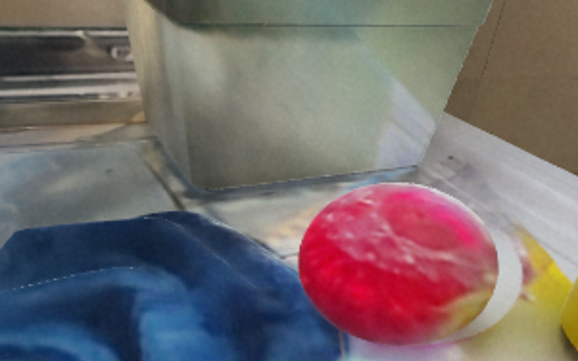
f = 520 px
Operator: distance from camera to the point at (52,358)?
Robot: approximately 12.5cm
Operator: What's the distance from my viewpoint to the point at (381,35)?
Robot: approximately 23.0cm
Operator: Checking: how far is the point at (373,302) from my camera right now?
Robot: approximately 14.3cm
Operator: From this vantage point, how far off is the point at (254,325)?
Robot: approximately 13.8cm
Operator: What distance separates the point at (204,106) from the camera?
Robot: approximately 20.9cm
